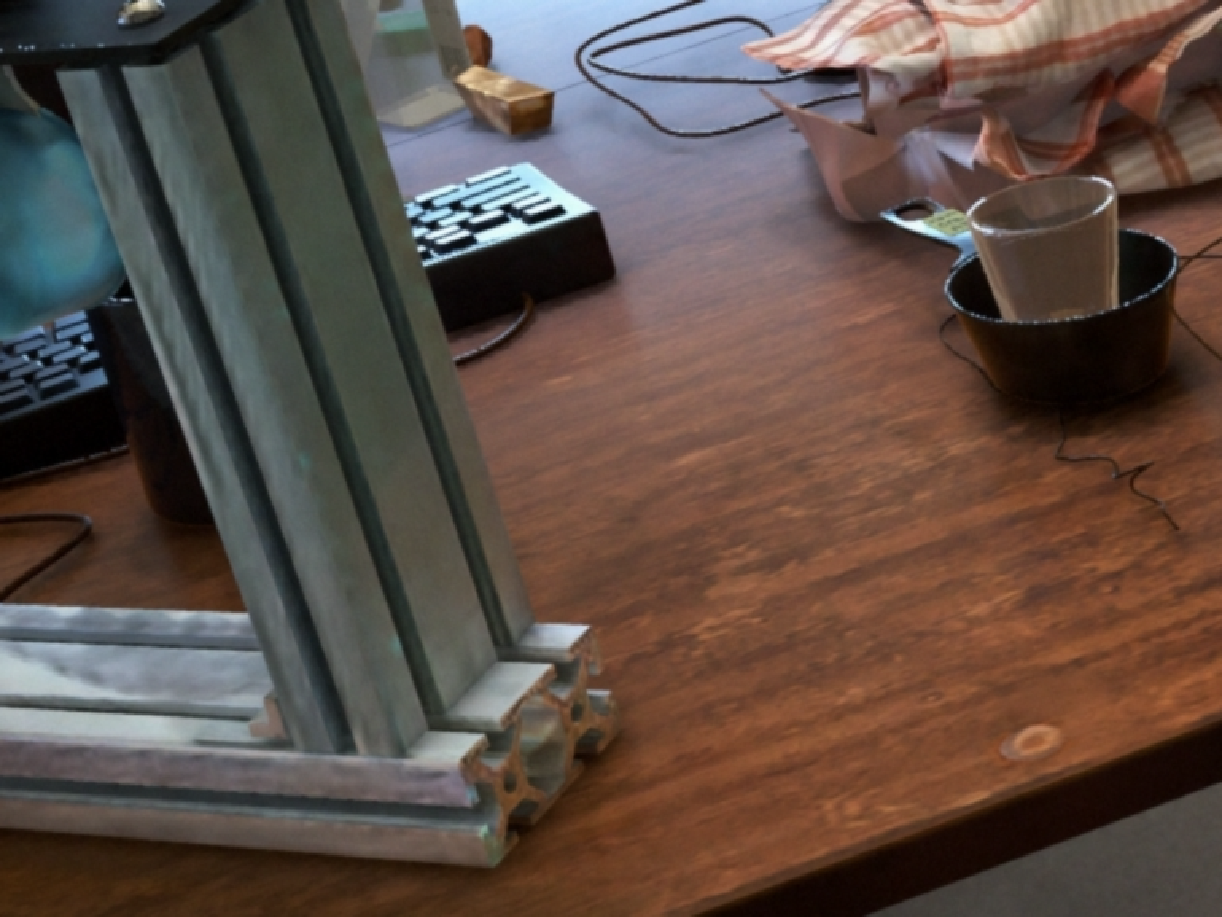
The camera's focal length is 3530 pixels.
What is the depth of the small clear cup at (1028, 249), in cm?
124.4
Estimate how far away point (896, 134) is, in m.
1.434
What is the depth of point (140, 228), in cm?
98.0
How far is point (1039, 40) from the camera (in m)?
1.371
